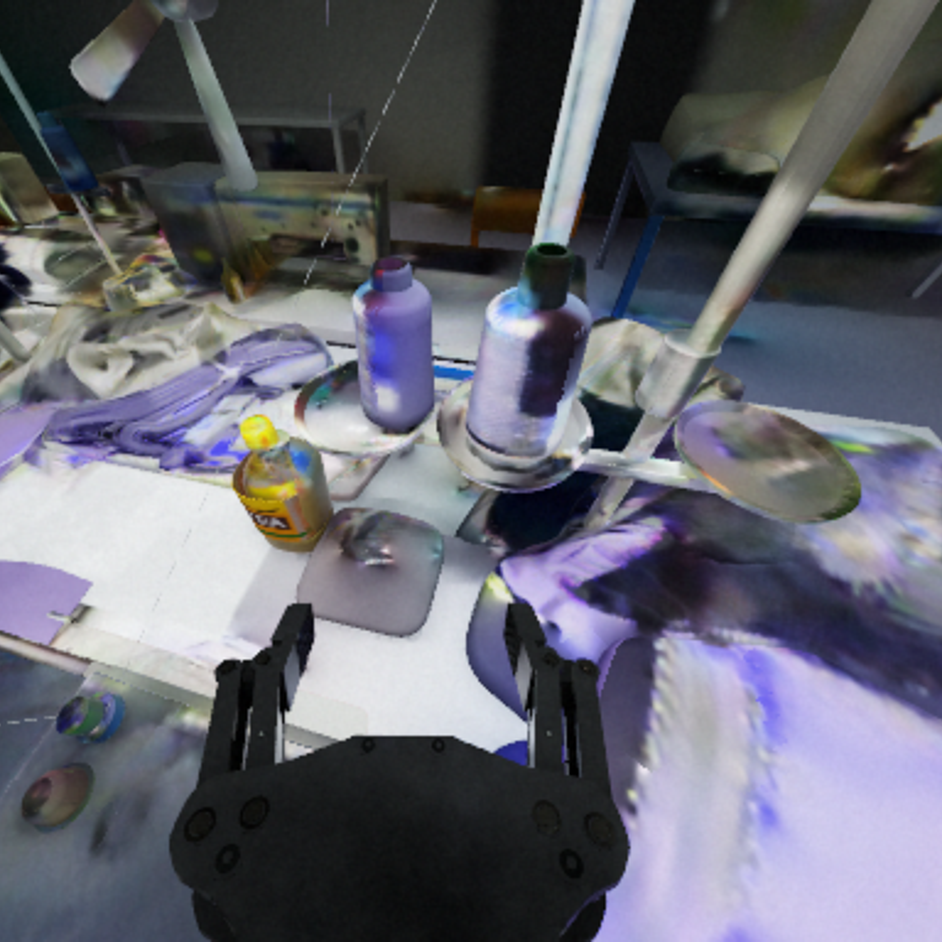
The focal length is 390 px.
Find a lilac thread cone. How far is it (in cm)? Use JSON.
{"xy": [393, 383], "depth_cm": 28.5}
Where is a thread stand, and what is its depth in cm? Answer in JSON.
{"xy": [724, 452], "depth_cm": 31.1}
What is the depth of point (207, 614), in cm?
47.1
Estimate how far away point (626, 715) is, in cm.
28.1
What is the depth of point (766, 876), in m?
0.213
